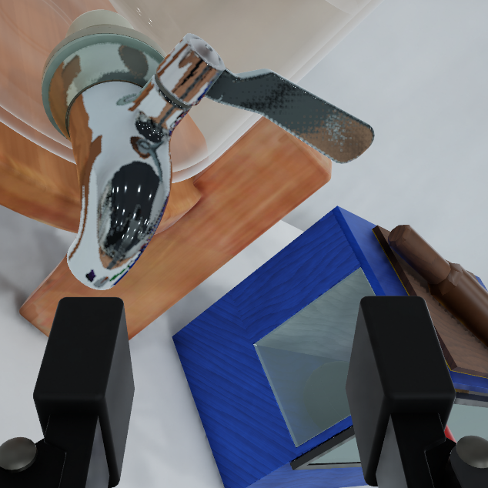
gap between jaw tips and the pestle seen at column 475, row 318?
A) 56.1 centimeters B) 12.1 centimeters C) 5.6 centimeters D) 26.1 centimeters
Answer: D
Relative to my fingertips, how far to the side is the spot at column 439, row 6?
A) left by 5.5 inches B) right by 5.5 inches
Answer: B
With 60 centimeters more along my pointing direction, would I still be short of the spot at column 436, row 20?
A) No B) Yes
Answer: A
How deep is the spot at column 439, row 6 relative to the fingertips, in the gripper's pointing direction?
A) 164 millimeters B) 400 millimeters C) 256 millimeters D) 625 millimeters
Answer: B
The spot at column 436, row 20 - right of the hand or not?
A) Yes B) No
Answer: A
